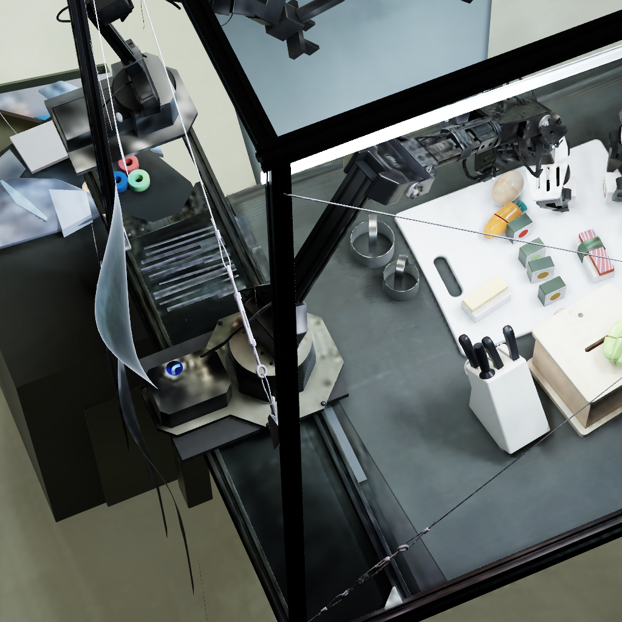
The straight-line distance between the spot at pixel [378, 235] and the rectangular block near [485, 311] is 0.22 m.
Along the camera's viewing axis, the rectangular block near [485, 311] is 3.32 m out.
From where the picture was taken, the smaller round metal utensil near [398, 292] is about 3.33 m away.
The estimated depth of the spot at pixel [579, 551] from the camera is 3.16 m.
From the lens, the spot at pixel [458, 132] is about 3.12 m away.
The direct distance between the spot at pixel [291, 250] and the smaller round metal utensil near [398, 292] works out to 1.22 m.
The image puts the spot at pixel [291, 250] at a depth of 2.12 m.
